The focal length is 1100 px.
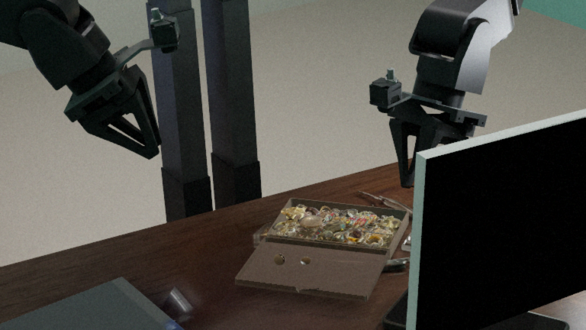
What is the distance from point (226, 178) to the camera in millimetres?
1844

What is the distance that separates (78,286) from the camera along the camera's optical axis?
1.179m

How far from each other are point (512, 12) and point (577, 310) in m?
0.343

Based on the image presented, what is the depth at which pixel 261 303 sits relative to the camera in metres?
1.136

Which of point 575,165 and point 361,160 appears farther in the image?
point 361,160

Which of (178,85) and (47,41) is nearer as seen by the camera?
(47,41)

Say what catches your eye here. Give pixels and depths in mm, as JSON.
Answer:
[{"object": "multicoloured bead bracelet", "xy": [370, 219], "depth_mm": 1224}, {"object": "beige oval disc", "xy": [312, 224], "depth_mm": 1228}, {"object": "large steel tweezers", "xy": [397, 207], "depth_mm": 1303}]

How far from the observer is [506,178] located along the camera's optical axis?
792 mm

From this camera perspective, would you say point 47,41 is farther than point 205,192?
No

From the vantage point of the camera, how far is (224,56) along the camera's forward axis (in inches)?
68.09

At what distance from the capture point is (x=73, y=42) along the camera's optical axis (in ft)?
3.552

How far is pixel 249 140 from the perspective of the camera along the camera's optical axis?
1.808 meters

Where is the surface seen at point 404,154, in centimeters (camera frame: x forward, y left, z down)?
(121.6, -12.3, -1.1)

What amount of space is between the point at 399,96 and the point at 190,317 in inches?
12.36

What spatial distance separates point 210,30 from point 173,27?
0.652 metres

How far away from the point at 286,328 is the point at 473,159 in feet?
1.276

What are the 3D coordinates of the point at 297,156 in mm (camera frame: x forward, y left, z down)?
(3190, -12, -25)

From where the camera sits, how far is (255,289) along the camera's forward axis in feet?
3.805
